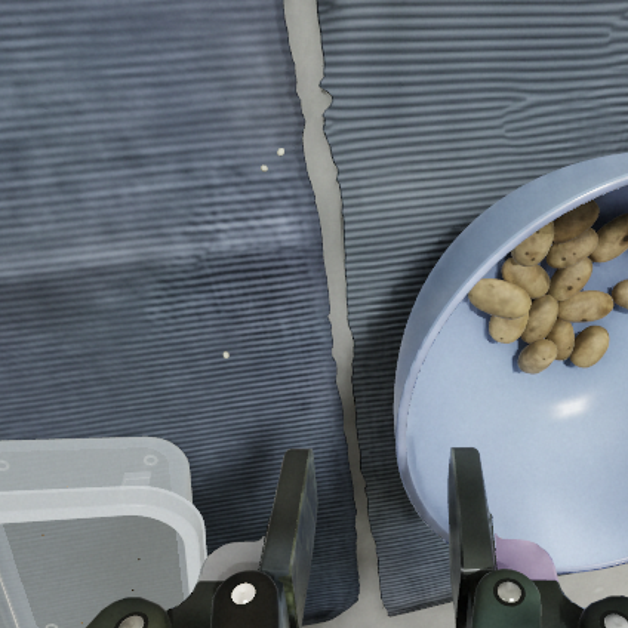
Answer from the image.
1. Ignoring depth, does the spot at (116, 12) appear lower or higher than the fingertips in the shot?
higher
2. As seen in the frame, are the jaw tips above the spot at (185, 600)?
yes
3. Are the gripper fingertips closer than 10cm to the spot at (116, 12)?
no
